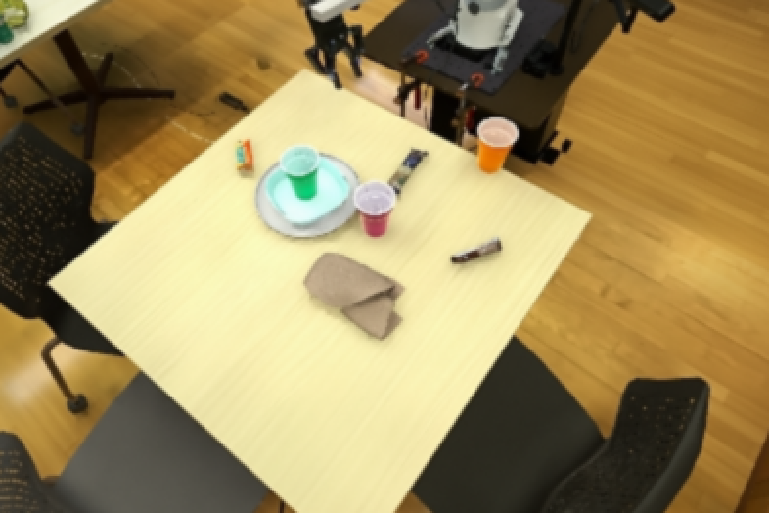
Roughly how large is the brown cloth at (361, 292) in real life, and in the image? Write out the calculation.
True size ~ 23.2 cm
Edges: (315, 260), (401, 320)
Size in the image = sqrt((401 - 315)**2 + (320 - 260)**2) = 105 px
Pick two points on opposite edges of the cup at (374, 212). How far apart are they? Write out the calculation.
True size ~ 13.0 cm
Edges: (374, 180), (374, 236)
Size in the image = 236 - 180 = 56 px
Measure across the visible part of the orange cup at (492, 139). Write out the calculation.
True size ~ 12.4 cm
Edges: (479, 166), (504, 119)
Size in the image = sqrt((504 - 479)**2 + (166 - 119)**2) = 53 px
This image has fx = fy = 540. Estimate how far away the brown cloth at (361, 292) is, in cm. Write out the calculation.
Depth = focal length * true size / size in the image = 540 * 23.2 / 105 = 119.3 cm
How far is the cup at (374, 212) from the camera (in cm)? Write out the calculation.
Depth = focal length * true size / size in the image = 540 * 13.0 / 56 = 125.4 cm
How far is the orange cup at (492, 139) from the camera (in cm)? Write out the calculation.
Depth = focal length * true size / size in the image = 540 * 12.4 / 53 = 126.3 cm
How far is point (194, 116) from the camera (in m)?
2.530
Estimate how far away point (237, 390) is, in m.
1.081
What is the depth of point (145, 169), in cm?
236.0
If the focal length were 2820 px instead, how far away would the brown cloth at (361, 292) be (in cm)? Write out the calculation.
Depth = focal length * true size / size in the image = 2820 * 23.2 / 105 = 623.1 cm
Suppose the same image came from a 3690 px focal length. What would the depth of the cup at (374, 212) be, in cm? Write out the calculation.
Depth = focal length * true size / size in the image = 3690 * 13.0 / 56 = 856.6 cm
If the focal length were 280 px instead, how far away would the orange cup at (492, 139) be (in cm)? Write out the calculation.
Depth = focal length * true size / size in the image = 280 * 12.4 / 53 = 65.5 cm
